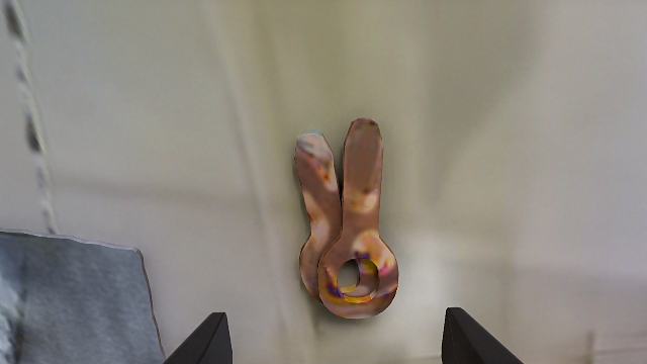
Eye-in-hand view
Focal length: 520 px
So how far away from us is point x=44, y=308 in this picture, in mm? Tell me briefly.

The range from the camera to point x=44, y=308 is 147 mm.

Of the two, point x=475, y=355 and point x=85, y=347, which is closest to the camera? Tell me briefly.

Comparing point x=475, y=355 with point x=85, y=347, the nearer to the camera is point x=475, y=355.

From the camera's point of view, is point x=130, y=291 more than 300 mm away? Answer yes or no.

No.

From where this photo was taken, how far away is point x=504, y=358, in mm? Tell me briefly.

Relative to the camera, point x=504, y=358 sits at a depth of 83 mm.

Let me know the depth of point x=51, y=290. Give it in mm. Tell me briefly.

From the viewpoint of this photo, point x=51, y=290 is 144 mm away.

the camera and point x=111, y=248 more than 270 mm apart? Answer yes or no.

No.

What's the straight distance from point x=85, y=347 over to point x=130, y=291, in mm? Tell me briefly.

The distance separating point x=85, y=347 and point x=130, y=291 is roughly 29 mm.

